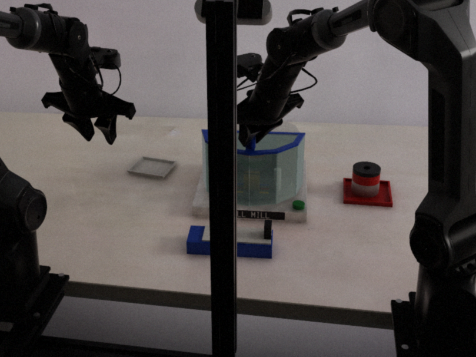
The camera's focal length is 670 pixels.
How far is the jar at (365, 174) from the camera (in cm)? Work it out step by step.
Actual span ≈ 7.1 cm
Edges: (364, 197), (367, 161)
Apparent span = √((367 - 364)² + (197 - 161)²) = 36 px
Depth = focal length × actual span / apparent span = 670 × 7.1 / 36 = 132.1 cm
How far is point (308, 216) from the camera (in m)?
1.229
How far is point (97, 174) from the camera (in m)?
1.403
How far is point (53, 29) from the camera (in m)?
0.928
